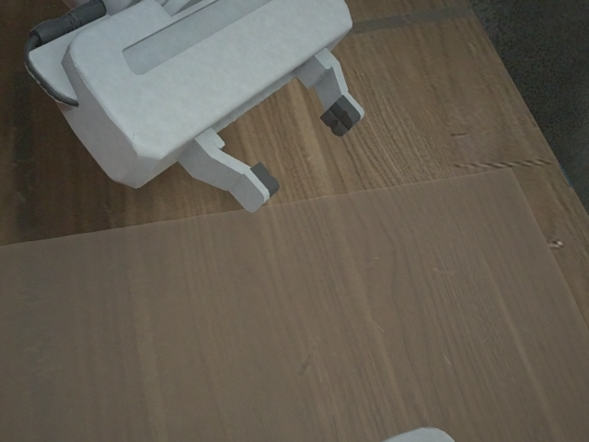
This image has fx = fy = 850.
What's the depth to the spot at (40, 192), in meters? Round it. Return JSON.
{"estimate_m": 0.76}

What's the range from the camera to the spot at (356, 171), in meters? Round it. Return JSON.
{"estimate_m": 0.78}

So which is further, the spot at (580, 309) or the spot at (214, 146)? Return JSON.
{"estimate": "spot at (580, 309)"}

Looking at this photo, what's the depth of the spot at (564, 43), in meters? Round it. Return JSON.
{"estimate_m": 1.34}

